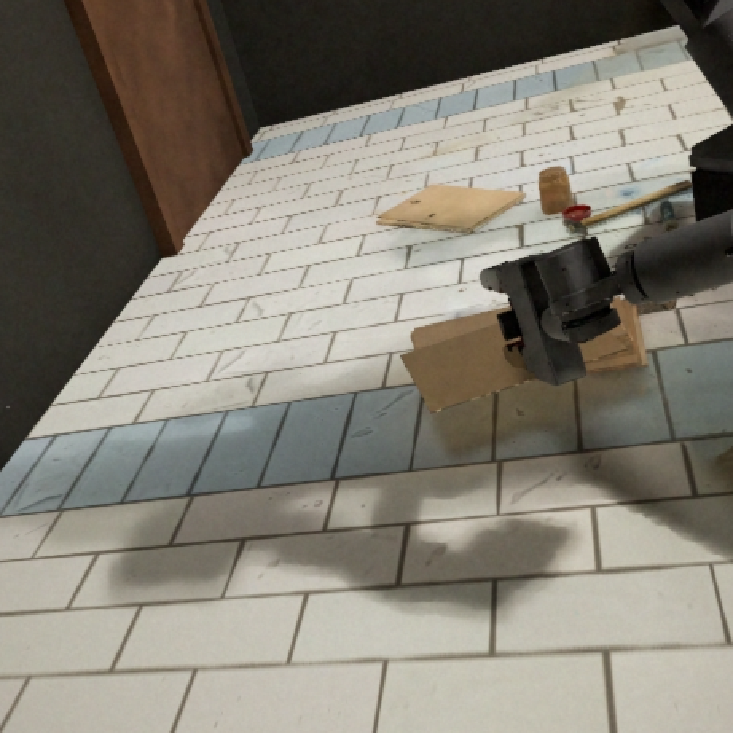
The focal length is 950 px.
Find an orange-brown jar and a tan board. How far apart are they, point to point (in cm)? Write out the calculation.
Orange-brown jar: at (558, 196), depth ~ 220.8 cm
Tan board: at (440, 201), depth ~ 249.4 cm
Offset in the image plane ~ 22.8 cm
Depth offset = 249.4 - 220.8 = 28.6 cm
Straight-line distance = sqrt(offset in the image plane**2 + depth offset**2) = sqrt(22.8**2 + 28.6**2) = 36.6 cm
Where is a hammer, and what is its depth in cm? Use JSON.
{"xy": [584, 231], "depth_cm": 207.7}
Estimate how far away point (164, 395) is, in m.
2.020
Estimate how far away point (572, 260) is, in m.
1.080
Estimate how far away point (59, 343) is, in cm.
222.2
